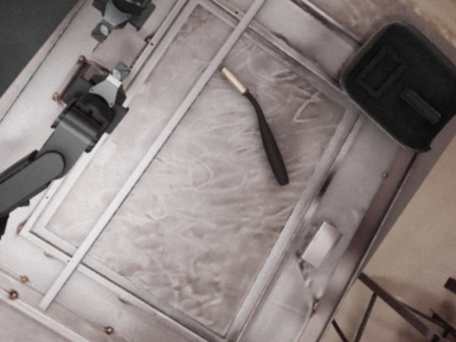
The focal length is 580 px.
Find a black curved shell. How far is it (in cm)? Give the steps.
Position in the image: (402, 55)
Opposite edges: (374, 121), (439, 50)
Apparent span = sqrt((439 - 374)**2 + (121 - 50)**2) = 96 px
Actual span ~ 21.3 cm
Depth = focal length * actual span / apparent span = 580 * 21.3 / 96 = 128.7 cm
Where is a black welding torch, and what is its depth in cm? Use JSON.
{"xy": [275, 160], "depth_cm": 130.8}
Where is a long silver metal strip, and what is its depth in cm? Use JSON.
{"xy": [87, 243], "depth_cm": 125.5}
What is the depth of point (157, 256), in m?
1.302
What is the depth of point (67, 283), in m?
1.265
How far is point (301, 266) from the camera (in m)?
1.351
